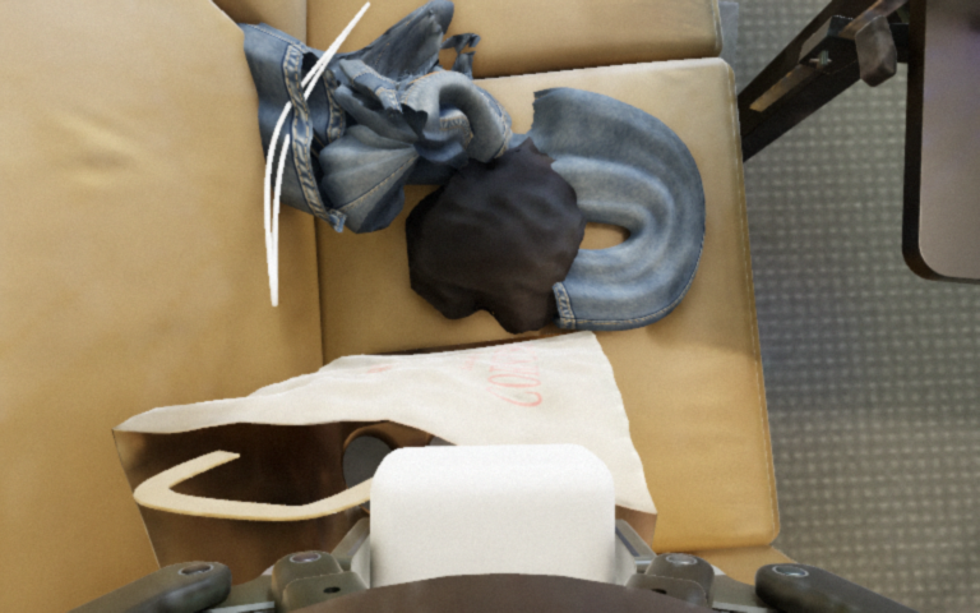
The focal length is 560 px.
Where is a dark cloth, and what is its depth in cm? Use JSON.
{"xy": [522, 245], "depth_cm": 56.4}
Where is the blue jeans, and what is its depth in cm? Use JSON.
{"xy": [397, 104], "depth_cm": 51.9}
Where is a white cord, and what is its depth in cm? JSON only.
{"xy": [273, 266], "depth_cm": 41.1}
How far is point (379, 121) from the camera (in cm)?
53.0
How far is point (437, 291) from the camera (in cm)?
60.9
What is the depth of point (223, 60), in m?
0.48
